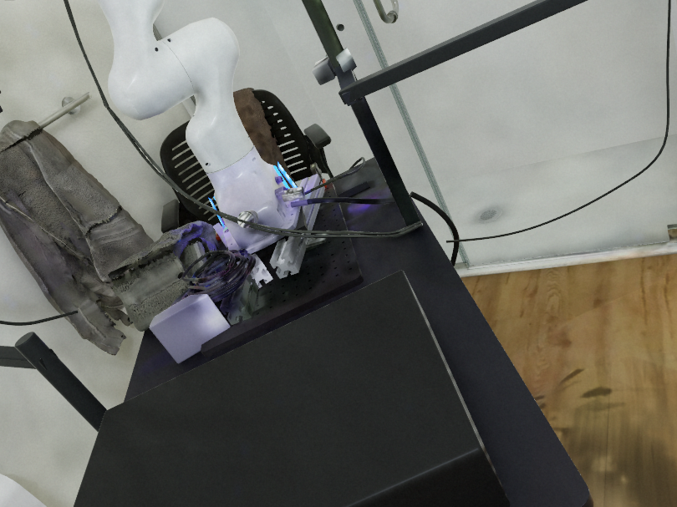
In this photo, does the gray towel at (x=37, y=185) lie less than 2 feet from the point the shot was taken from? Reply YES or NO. NO
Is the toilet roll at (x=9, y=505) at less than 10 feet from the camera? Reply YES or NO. YES
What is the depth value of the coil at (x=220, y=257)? about 3.6 feet
